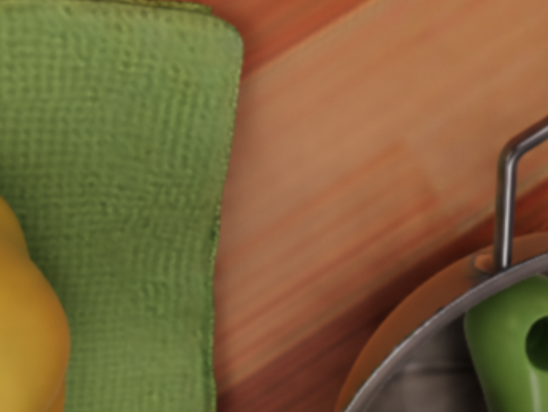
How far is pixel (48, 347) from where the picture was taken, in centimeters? 9.9
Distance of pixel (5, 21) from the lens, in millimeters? 125
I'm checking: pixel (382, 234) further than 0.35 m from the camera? No.
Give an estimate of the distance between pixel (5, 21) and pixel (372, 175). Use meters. 0.076
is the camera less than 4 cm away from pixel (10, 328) No.
